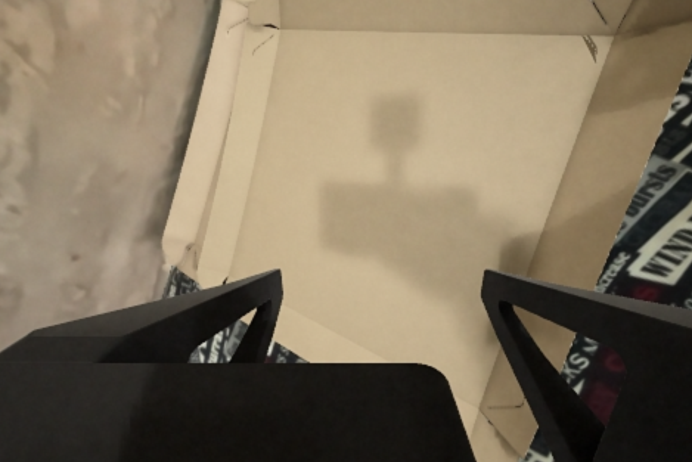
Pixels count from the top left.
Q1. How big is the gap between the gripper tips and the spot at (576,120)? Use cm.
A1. 20.9 centimeters

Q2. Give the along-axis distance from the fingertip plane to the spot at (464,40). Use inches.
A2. 6.6 inches

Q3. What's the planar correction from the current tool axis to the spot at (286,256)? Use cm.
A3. left 10.0 centimeters / down 8.4 centimeters

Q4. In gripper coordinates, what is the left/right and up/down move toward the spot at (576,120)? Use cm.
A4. right 16.0 centimeters / up 7.2 centimeters

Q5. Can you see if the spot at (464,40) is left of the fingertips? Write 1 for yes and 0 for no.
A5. 0

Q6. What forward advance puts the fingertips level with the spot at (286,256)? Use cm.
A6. 18.9 centimeters

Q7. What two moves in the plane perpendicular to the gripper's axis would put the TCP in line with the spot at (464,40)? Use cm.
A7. right 8.4 centimeters / up 14.2 centimeters

